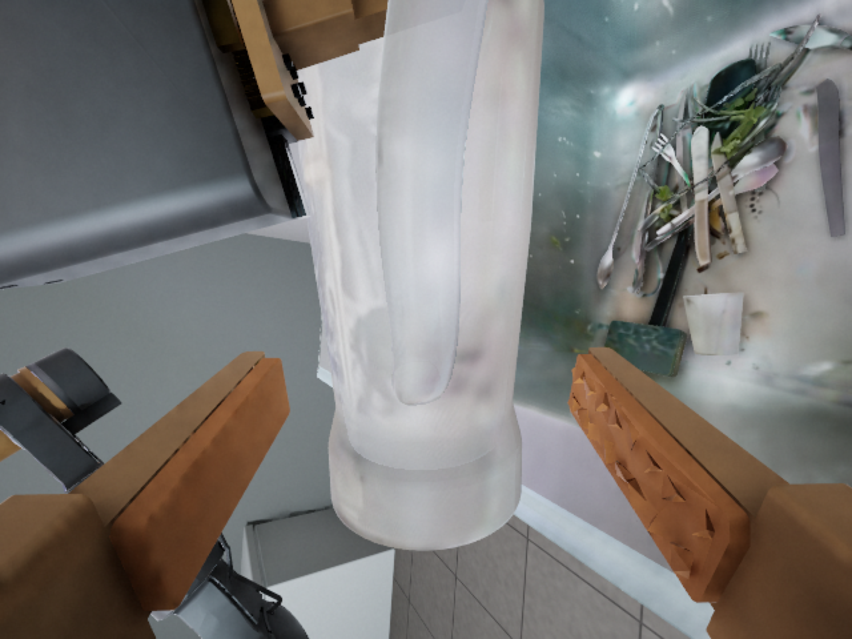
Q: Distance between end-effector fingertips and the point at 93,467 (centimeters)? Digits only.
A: 44.0
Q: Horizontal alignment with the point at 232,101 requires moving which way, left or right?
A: left
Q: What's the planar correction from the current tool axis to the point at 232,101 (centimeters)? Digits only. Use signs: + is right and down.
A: [-5.1, -5.5]
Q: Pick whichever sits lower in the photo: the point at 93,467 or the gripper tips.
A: the point at 93,467
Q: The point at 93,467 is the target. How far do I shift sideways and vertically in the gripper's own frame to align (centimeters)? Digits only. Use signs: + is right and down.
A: [-31.7, 22.0]
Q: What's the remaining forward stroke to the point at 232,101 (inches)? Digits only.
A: 2.0
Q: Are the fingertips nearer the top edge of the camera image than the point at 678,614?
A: yes
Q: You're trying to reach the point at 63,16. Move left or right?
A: left
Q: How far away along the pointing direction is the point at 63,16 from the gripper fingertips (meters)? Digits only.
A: 0.044
